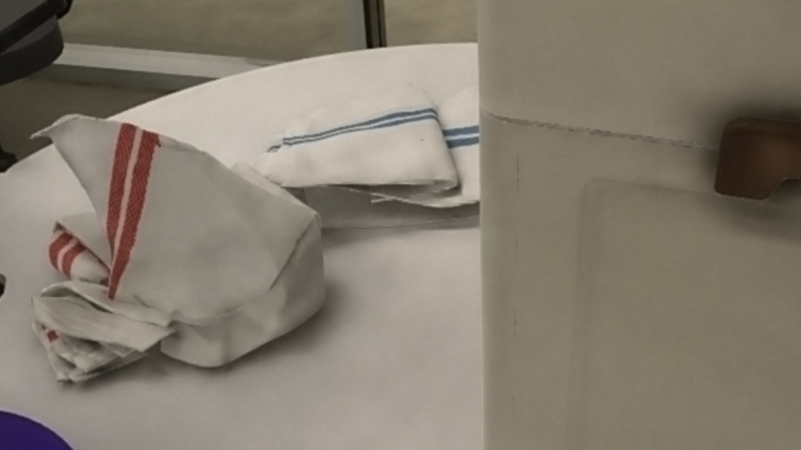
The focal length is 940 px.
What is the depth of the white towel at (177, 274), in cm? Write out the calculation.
True size: about 14.2 cm
Opposite edges: (176, 140), (178, 359)
Apparent size = sqrt((178 - 176)^2 + (359 - 140)^2) = 219 px
Depth = focal length * true size / apparent size = 940 * 14.2 / 219 = 60.9 cm
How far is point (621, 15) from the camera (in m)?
0.29
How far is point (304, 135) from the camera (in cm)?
79.0
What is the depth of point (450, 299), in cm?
65.6
